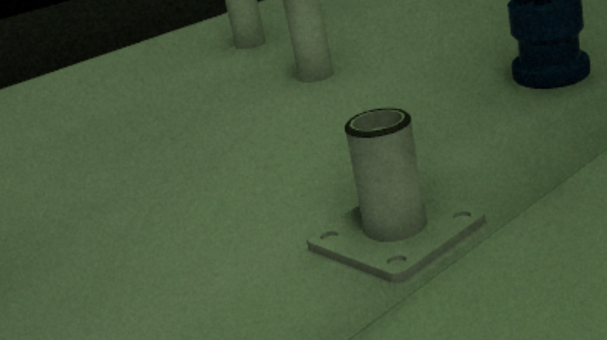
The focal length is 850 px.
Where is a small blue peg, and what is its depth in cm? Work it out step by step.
Pixel: (554, 29)
Edge pixels: (510, 26), (583, 21)
Size in pixels = √((583 - 510)² + (26 - 21)²) = 73 px
Actual size ≈ 1.3 cm
Distance = focal length · actual size / size in pixels = 850 · 1.3 / 73 = 15.1 cm
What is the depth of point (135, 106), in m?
0.18
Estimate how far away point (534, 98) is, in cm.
15.2
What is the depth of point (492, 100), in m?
0.15
